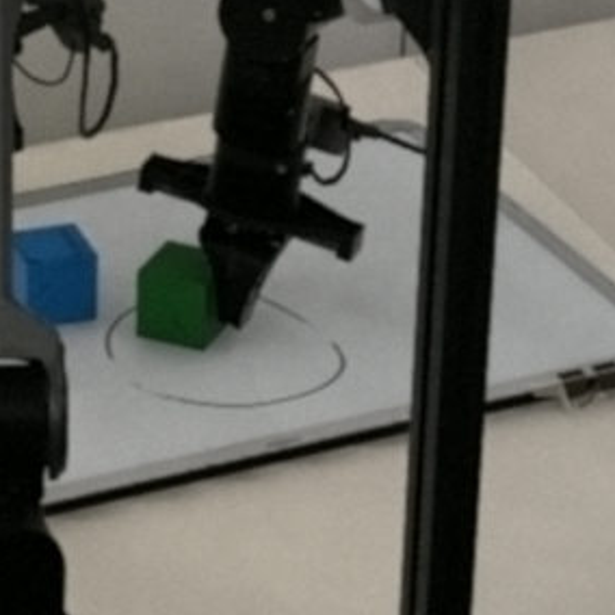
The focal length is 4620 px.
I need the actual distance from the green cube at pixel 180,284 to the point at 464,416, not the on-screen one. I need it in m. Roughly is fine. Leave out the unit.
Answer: 0.4
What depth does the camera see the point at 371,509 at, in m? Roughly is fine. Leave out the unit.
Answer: 2.8
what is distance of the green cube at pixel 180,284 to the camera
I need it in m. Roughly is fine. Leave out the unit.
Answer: 2.9
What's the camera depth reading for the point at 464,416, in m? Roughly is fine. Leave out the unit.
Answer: 2.5
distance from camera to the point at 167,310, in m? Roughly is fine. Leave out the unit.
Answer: 2.9
